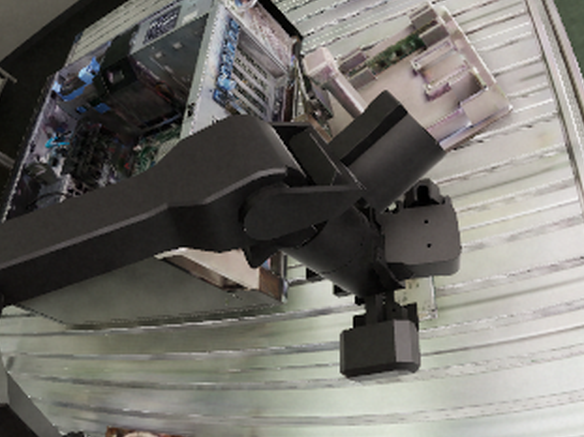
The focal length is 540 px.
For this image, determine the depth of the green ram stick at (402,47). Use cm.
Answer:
63.1
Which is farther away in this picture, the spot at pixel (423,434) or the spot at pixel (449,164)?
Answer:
spot at pixel (449,164)
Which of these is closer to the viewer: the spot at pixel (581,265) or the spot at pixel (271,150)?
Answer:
spot at pixel (271,150)
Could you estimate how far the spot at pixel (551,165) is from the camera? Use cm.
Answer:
48.6
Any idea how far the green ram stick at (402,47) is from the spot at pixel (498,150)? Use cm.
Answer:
19.3
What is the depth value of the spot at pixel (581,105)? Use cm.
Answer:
48.7
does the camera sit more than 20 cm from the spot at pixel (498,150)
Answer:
Yes
